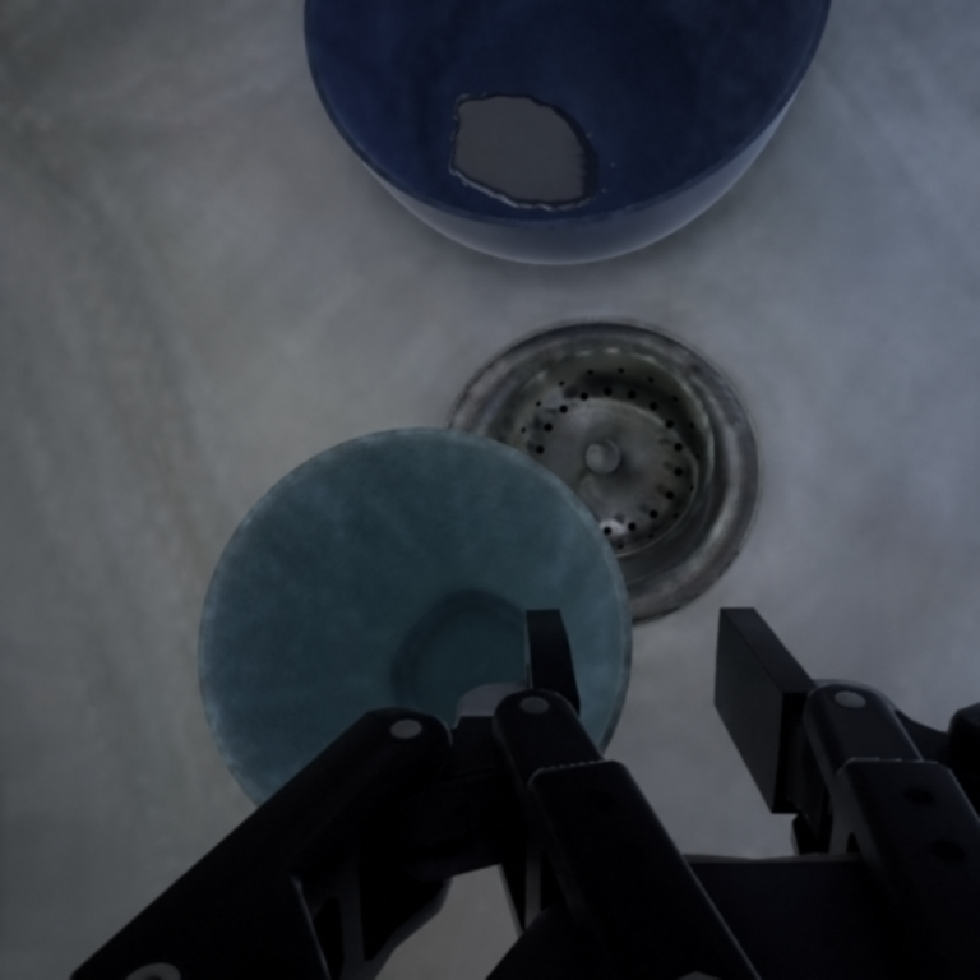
### Tell me the sideways distance I'd have to cover to line up with the spot at pixel (x=170, y=200).
[1] right by 0.161 m [2] left by 0.161 m
2

### Need the left-right offset of the spot at pixel (x=494, y=467) wrt the fingertips.
[1] right by 0.028 m [2] left by 0.028 m
2

### From the wrist camera view, how far is the spot at pixel (x=301, y=659) from the fingertips?
[1] 0.174 m [2] 0.095 m
2

